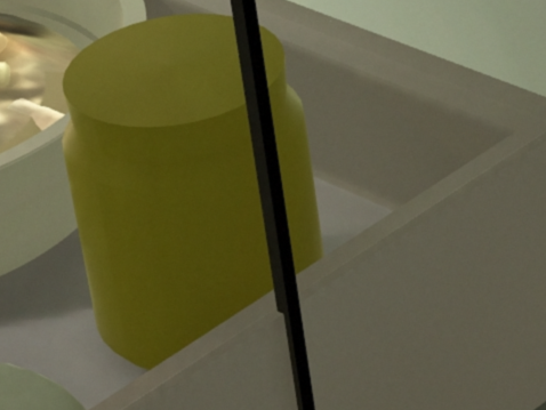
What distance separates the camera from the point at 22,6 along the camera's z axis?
37.66 inches

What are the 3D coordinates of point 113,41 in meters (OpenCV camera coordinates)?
(-0.043, -0.045, 0.811)

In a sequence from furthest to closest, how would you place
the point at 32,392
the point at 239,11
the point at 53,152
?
the point at 53,152 → the point at 32,392 → the point at 239,11

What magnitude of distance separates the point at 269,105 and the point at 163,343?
109 millimetres

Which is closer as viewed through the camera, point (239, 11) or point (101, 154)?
point (239, 11)

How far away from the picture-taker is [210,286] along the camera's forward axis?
0.792 m

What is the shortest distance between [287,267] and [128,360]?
0.089 metres

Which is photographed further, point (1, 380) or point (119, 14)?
point (119, 14)

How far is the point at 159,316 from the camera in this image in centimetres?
79.9

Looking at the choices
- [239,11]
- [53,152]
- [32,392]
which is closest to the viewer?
[239,11]

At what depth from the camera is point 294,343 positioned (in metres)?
0.753

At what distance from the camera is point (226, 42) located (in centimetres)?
80.2

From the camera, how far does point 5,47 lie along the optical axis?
0.921 m

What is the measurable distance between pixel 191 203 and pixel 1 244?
9.9cm

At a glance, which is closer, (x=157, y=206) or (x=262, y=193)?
(x=262, y=193)

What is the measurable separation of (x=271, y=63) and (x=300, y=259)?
5.5 centimetres

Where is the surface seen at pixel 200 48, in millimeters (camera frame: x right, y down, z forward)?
(-20, -42, 800)

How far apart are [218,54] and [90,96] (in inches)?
1.45

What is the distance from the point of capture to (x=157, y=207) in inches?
30.68

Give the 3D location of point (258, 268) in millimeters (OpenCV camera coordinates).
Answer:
(-4, 17, 795)

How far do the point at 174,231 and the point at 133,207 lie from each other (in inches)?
0.49

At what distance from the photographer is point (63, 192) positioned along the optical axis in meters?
0.867

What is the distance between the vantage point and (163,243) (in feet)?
2.577
